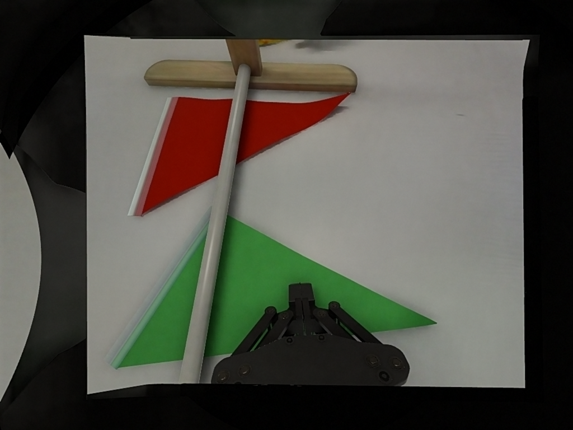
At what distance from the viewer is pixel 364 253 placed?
187mm

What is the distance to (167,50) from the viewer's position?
280 millimetres

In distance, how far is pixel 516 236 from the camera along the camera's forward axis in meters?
0.185

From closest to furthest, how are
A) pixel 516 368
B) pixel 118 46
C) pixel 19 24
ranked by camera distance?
pixel 19 24
pixel 516 368
pixel 118 46

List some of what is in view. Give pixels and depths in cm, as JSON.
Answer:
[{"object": "wooden stand", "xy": [303, 79], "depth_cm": 23.9}, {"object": "red triangle flag", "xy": [186, 157], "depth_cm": 22.4}]

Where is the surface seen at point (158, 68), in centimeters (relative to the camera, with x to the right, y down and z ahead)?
(-14.0, -16.0, 25.6)

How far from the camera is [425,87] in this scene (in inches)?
9.48

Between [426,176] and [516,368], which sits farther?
[426,176]

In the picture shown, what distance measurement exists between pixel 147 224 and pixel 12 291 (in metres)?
0.116

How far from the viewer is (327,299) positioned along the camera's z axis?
0.575ft

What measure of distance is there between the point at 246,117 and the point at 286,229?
4.92 inches

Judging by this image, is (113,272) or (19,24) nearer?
(19,24)

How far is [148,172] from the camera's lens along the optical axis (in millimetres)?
221

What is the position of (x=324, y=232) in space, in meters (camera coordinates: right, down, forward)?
(0.032, 0.015, 0.194)

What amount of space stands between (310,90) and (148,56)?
201 millimetres

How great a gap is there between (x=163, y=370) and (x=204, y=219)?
113 millimetres

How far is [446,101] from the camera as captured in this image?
234 mm

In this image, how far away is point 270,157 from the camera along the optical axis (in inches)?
8.74
